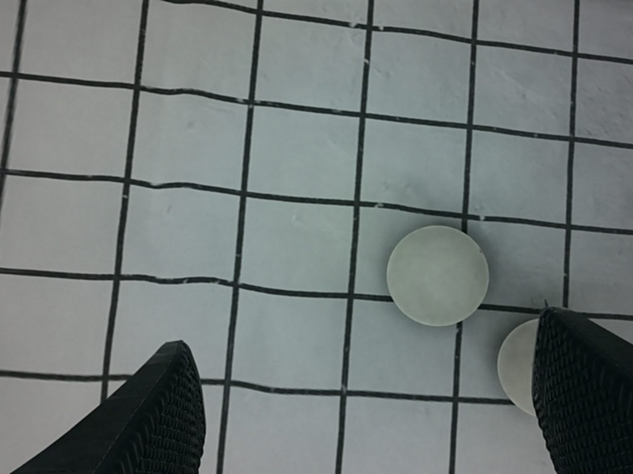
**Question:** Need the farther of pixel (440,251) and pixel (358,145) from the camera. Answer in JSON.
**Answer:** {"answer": "pixel (358,145)"}

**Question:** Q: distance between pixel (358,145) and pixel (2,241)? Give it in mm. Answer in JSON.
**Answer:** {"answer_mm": 148}

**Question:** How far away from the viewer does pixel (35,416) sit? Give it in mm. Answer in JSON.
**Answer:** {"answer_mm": 236}

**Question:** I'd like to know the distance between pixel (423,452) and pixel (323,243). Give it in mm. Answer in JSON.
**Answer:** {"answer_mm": 97}

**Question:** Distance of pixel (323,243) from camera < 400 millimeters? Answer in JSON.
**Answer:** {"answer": true}

